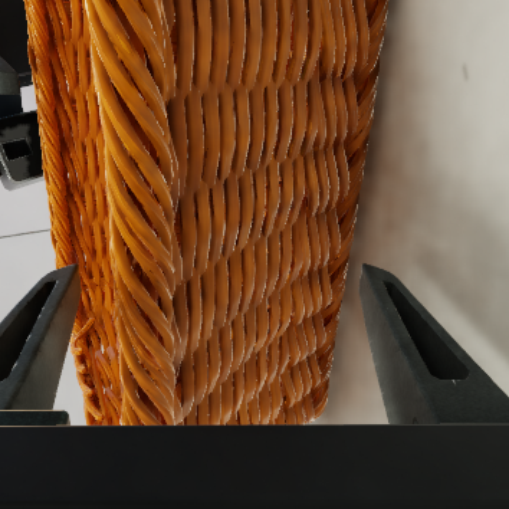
Give the two-axis move, ignoring depth, that centers the gripper on the spot at <314, 306>. Use cm.
right by 3.2 cm, down by 3.3 cm
What's the approach-axis offset to the spot at <315, 309> from the fingertips, in cm?
3.9 cm
Which horizontal and vertical shift centers the end effector on the spot at <315, 309>, in cm?
right by 3.2 cm, down by 3.5 cm
